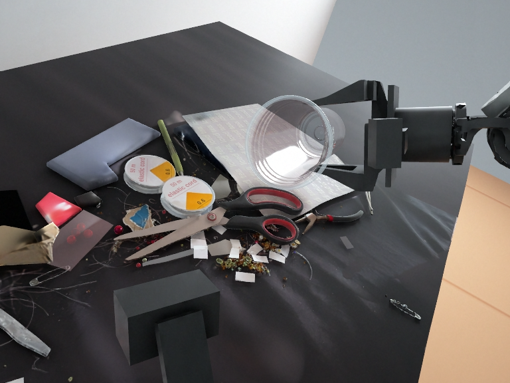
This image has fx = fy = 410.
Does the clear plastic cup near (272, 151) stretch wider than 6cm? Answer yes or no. Yes
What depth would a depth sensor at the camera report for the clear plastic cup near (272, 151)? 44.7cm
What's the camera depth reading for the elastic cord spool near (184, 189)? 50.0cm
